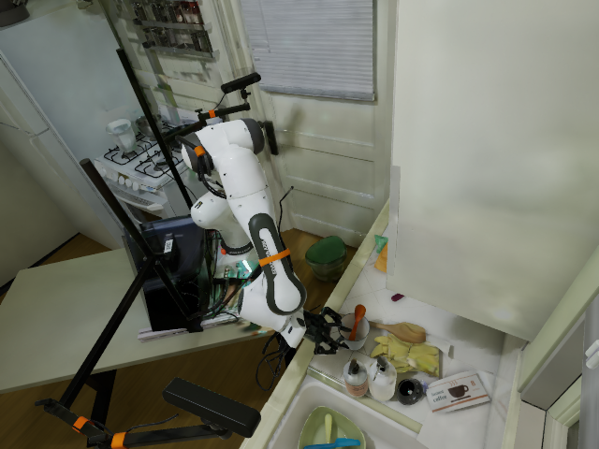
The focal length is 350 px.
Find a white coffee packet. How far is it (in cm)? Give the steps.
Position in the image: (464, 387)
Edges: (427, 397), (481, 386)
Apparent span = √((481 − 427)² + (397 − 386)²) = 55 px
Actual span ≈ 15.1 cm
Distance = focal length × actual span / apparent span = 350 × 15.1 / 55 = 96.1 cm
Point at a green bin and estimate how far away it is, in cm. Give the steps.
Position in the image: (328, 255)
Edges: (318, 241), (339, 276)
Apparent span = √((339 − 318)² + (276 − 241)²) = 41 px
Actual span ≈ 29.2 cm
Distance = focal length × actual span / apparent span = 350 × 29.2 / 41 = 249.3 cm
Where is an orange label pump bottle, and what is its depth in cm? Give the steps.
Position in the image: (352, 383)
Edges: (344, 378), (367, 378)
Apparent span = 367 − 344 = 23 px
Actual span ≈ 6.4 cm
Distance = focal length × actual span / apparent span = 350 × 6.4 / 23 = 97.4 cm
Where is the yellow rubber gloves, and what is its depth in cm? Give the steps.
Position in the image: (421, 354)
Edges: (374, 349), (438, 362)
Apparent span = √((438 − 374)² + (362 − 349)²) = 65 px
Actual span ≈ 18.9 cm
Distance = focal length × actual span / apparent span = 350 × 18.9 / 65 = 101.8 cm
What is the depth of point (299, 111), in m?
2.020
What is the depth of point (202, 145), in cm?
84.2
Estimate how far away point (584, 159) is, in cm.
45.1
